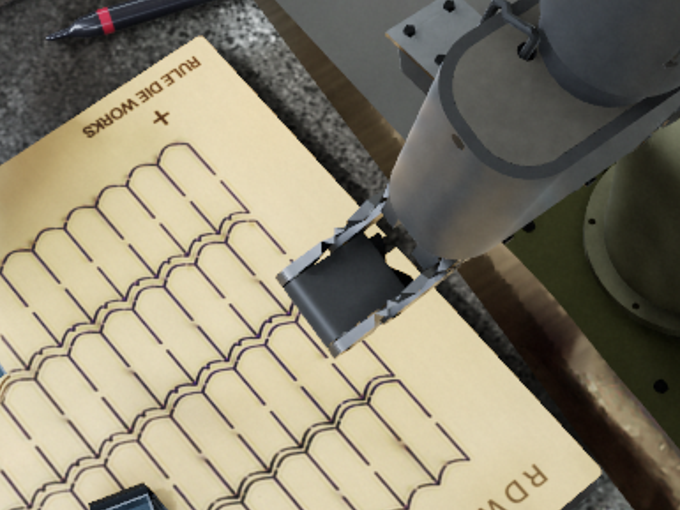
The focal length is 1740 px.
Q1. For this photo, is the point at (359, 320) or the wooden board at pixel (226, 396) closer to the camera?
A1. point at (359, 320)

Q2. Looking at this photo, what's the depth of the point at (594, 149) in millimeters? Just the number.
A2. 448

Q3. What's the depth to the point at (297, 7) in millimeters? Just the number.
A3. 2066

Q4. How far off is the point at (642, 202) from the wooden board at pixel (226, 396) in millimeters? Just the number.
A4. 671

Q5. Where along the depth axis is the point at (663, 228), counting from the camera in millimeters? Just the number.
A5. 1363

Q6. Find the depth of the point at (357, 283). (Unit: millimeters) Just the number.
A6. 566

